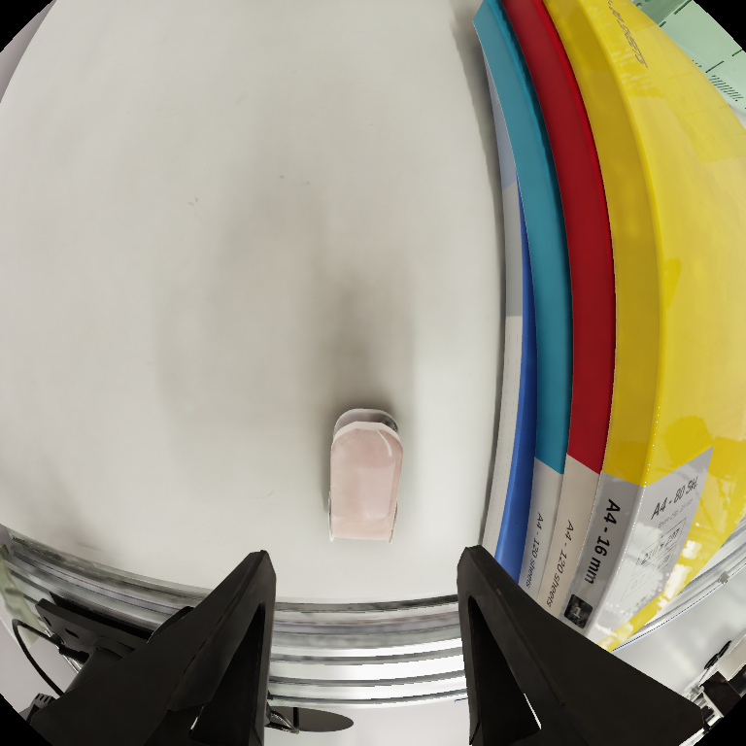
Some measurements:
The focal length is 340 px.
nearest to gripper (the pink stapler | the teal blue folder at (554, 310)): the pink stapler
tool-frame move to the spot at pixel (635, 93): right 0.084m, up 0.146m and forward 0.021m
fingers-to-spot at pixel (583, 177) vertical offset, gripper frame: up 0.114m
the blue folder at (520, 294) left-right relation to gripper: right
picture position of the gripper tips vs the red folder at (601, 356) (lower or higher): lower
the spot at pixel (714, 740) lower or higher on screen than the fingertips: lower
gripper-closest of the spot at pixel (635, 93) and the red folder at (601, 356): the red folder at (601, 356)
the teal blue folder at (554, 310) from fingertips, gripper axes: right 0.068m, up 0.067m and forward 0.045m
